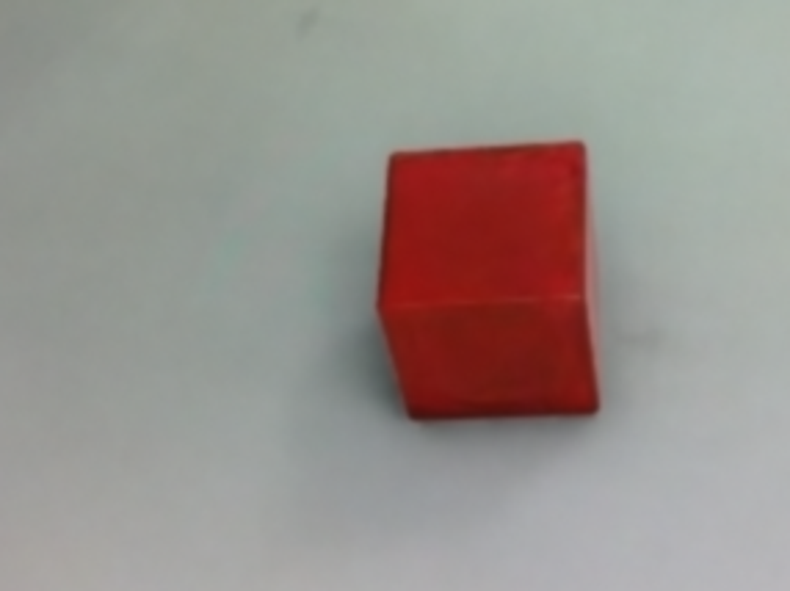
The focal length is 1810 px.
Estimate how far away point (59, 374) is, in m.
0.492
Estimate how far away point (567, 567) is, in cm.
43.5
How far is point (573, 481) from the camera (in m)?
0.449
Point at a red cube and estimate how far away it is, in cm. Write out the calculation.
Location: (495, 305)
Edges: (482, 146), (492, 416)
Apparent span = sqrt((492 - 482)^2 + (416 - 146)^2) = 270 px
Real span ≈ 6.8 cm
Depth = focal length * real span / apparent span = 1810 * 6.8 / 270 = 45.6 cm
